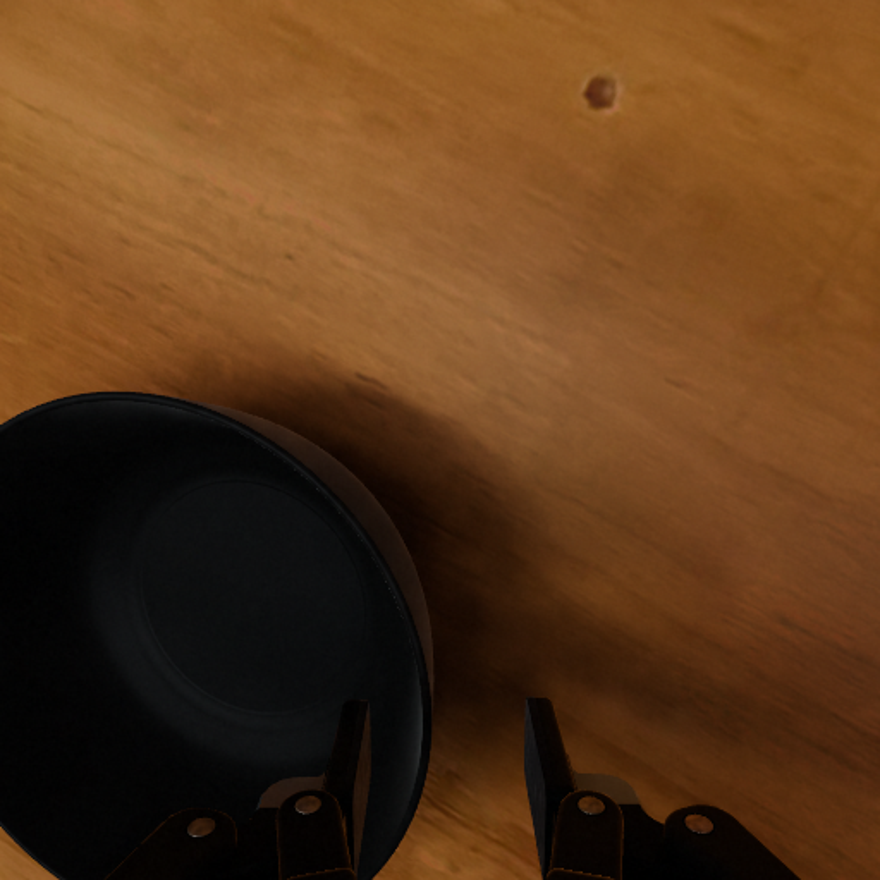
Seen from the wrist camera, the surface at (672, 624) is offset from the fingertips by 7 centimeters to the right.
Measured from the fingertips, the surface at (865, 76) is 20 centimeters away.
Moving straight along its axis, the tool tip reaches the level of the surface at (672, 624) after 5 centimeters.
